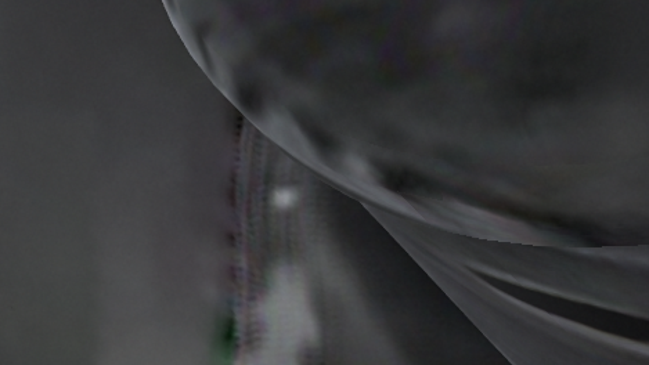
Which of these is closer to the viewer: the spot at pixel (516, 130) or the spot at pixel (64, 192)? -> the spot at pixel (516, 130)
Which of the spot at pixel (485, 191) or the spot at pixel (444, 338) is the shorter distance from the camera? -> the spot at pixel (485, 191)
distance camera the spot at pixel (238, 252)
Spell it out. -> five hundred four millimetres
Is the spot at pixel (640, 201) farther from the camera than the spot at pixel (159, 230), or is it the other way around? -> the spot at pixel (159, 230)
